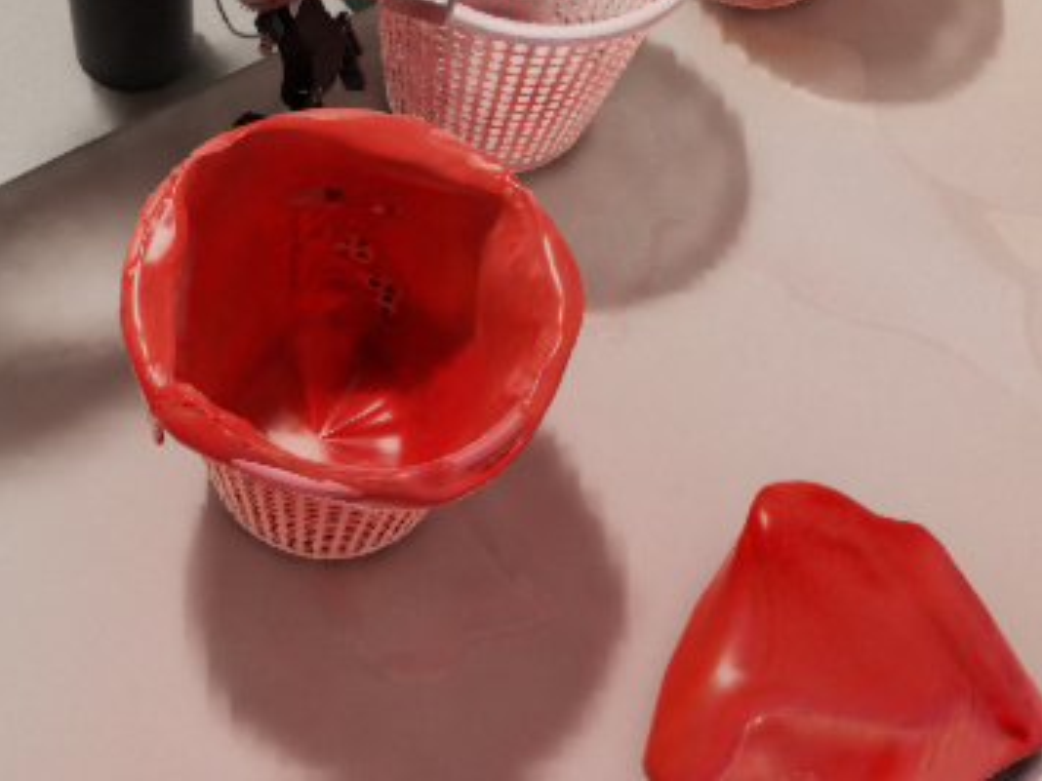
The 3D distance between the lined pink basket at pixel (250, 314) and the pink basket at pixel (446, 74) comes to 0.26 metres.
The lined pink basket at pixel (250, 314) measures 0.30 metres across.
